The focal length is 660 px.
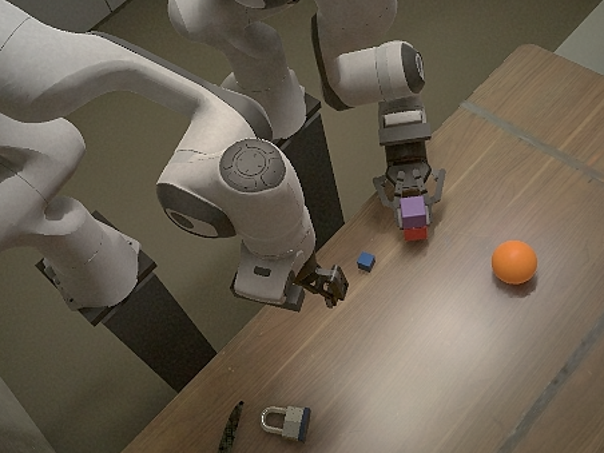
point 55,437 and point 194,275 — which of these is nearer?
point 55,437

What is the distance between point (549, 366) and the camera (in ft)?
3.62

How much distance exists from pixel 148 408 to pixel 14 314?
2.193 ft

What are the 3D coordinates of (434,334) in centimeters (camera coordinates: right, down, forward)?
(23.0, 18.7, 116.2)

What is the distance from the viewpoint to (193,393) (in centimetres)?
117.9

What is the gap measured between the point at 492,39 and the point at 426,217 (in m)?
1.68

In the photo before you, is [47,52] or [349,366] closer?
[47,52]

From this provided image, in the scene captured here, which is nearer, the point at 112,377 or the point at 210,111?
the point at 210,111

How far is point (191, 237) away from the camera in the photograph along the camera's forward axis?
240.8 centimetres

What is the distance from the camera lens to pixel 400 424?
43.09 inches

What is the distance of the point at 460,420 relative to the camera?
1.08 metres

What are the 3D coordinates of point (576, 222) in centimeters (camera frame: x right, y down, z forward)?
(49.6, -0.7, 122.7)

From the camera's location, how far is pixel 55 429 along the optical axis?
2115mm

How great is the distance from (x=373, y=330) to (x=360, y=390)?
111 mm

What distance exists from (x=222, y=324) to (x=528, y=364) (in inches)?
50.13

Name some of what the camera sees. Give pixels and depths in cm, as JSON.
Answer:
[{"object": "purple block", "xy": [412, 207], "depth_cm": 117.7}, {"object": "orange ball", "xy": [508, 261], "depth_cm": 113.4}, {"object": "knife", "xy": [227, 441], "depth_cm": 112.1}]

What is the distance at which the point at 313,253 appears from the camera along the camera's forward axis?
2.858 ft

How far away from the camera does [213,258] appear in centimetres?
234.6
